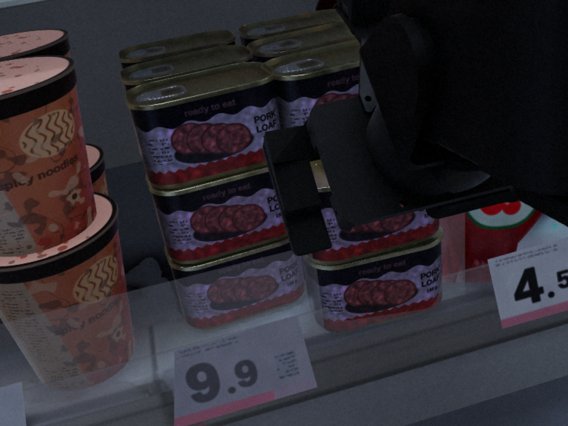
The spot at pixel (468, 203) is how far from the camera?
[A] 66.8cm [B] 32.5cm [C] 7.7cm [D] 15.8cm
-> B
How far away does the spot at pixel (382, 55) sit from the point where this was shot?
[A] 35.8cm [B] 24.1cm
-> B
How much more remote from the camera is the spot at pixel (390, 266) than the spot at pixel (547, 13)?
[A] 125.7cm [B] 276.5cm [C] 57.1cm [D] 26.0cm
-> D
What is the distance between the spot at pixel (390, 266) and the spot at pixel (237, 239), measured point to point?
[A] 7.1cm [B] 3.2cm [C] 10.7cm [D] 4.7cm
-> C
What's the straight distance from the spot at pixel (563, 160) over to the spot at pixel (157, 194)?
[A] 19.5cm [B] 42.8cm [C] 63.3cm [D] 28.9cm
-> D
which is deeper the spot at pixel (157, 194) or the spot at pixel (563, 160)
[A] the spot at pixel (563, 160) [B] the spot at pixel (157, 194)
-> B
